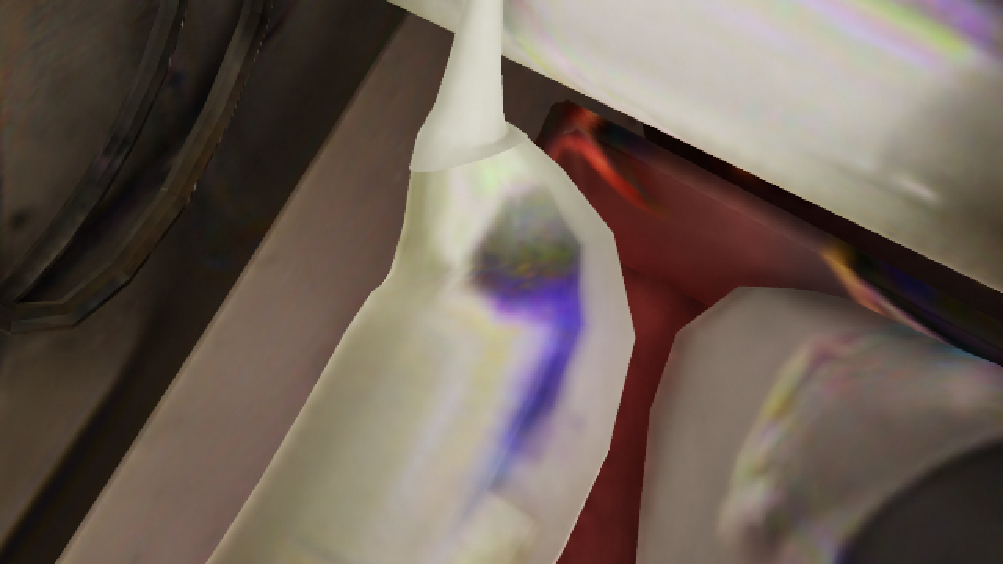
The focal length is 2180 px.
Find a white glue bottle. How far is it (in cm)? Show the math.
Position in the image: (456, 428)
Opposite edges: (341, 337), (598, 472)
Size in the image = sqrt((598 - 341)**2 + (472 - 337)**2) = 290 px
Real size ~ 4.5 cm
Distance from the camera = focal length * real size / size in the image = 2180 * 4.5 / 290 = 33.8 cm
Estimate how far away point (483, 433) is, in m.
0.323
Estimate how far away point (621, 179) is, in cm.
38.2
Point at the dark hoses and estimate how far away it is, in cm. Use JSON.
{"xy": [160, 50], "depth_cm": 44.6}
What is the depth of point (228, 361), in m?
0.413
